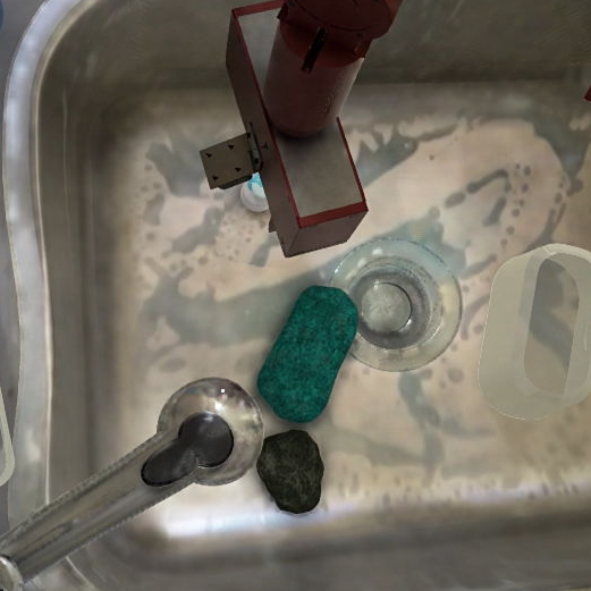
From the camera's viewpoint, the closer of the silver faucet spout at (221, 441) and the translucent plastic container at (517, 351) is the silver faucet spout.
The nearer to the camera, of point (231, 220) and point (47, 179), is point (47, 179).
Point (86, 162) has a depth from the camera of 814 millimeters.
